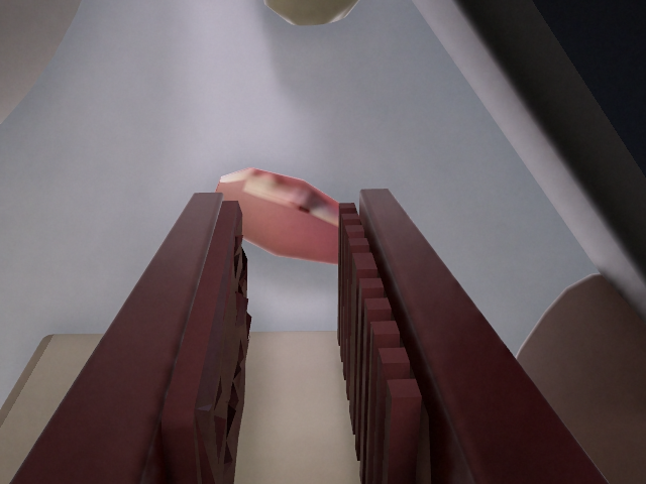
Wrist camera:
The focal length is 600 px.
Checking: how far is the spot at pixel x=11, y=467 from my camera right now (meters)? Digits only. 0.082
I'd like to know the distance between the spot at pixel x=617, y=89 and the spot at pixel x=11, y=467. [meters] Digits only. 0.086
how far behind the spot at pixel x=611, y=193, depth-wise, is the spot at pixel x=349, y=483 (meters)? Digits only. 0.029
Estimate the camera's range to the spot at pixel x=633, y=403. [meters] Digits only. 0.068
